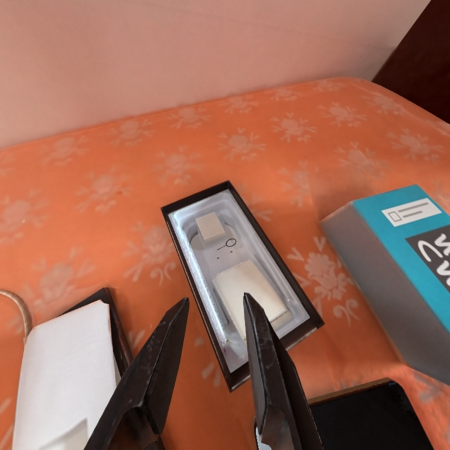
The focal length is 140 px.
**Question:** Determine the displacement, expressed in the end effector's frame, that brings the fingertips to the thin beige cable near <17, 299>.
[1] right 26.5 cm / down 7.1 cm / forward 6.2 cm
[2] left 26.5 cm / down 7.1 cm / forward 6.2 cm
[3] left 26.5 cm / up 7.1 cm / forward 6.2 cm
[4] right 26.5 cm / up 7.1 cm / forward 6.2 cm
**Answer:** 2

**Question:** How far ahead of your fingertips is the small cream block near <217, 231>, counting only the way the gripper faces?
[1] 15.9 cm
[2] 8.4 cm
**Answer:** 2

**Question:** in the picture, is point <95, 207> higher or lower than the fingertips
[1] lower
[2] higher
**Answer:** 2

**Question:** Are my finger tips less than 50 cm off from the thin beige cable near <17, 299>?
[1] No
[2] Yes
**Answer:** 2

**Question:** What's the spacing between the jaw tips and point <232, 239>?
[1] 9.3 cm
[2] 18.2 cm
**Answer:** 1

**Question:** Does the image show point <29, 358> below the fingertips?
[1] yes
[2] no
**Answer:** 1

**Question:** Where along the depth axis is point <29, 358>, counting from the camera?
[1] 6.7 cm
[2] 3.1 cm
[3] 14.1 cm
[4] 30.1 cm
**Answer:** 3

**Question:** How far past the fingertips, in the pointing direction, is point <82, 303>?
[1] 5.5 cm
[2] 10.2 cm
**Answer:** 1

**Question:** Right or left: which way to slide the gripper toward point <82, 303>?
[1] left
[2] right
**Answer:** 1

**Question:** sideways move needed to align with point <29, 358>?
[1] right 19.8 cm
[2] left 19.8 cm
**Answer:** 2

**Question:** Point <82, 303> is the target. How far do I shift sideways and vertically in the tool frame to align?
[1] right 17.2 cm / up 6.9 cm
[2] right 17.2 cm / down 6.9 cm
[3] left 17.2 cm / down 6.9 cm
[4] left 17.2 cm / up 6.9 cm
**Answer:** 3

